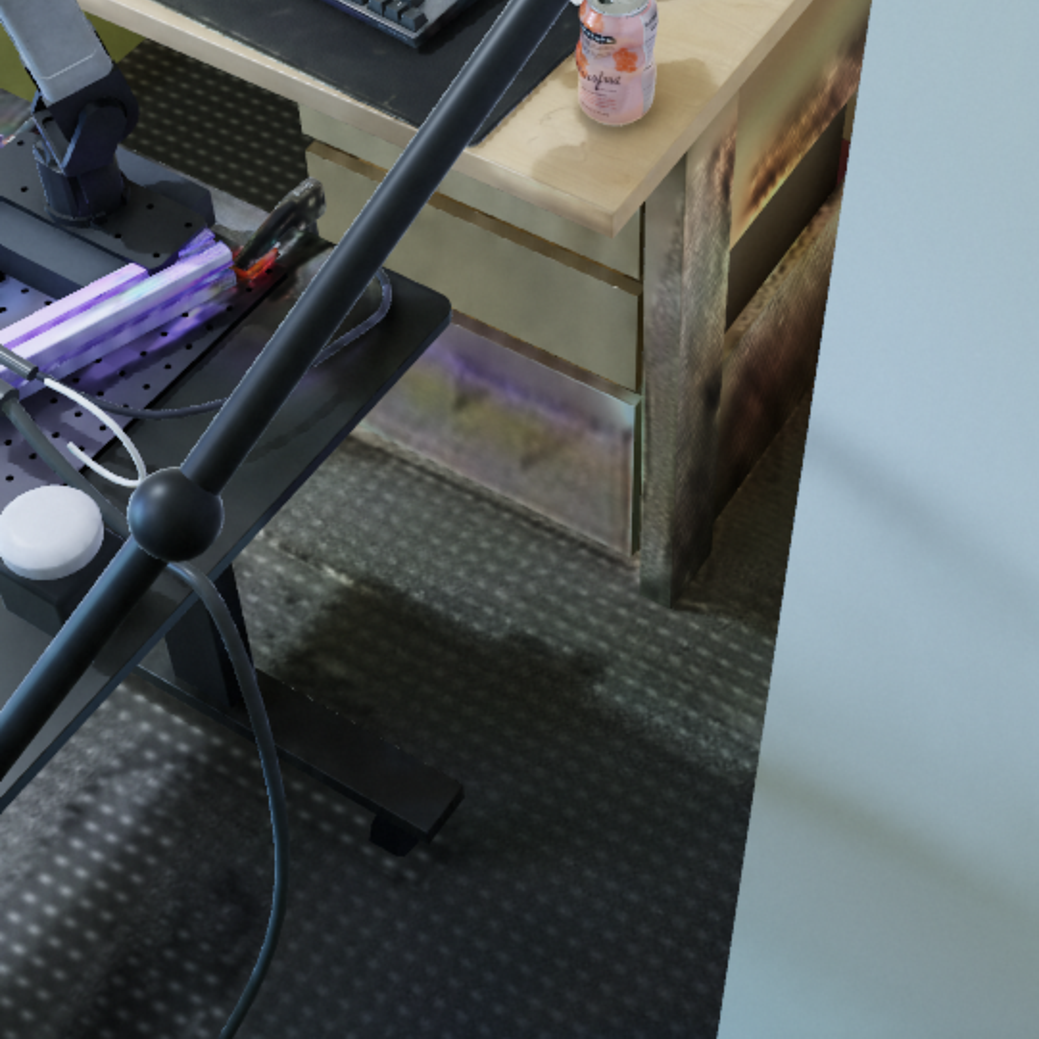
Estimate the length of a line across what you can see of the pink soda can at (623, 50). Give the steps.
Real size ≈ 7.0 cm
Edges: (576, 49), (654, 52)
Apparent size = √((654 - 576)² + (52 - 49)²) = 78 px
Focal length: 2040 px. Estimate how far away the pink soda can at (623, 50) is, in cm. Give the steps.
Depth = focal length · real size / apparent size = 2040 · 7.0 / 78 = 183.1 cm
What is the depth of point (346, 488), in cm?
250.2
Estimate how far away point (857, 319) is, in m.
1.019
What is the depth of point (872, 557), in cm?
115.8
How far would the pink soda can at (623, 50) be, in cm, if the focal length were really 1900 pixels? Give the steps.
Depth = focal length · real size / apparent size = 1900 · 7.0 / 78 = 170.5 cm
